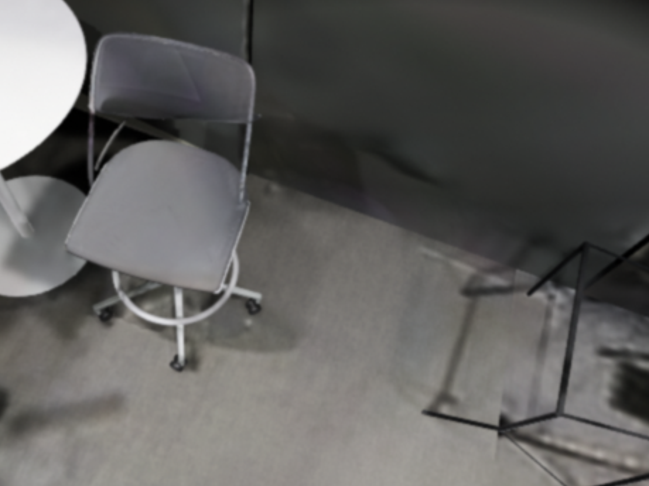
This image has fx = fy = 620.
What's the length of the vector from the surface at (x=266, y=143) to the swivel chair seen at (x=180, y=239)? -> roughly 0.96 m
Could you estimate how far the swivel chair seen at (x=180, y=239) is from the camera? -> roughly 1.92 m
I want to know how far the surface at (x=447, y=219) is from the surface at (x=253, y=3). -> roughly 1.29 m
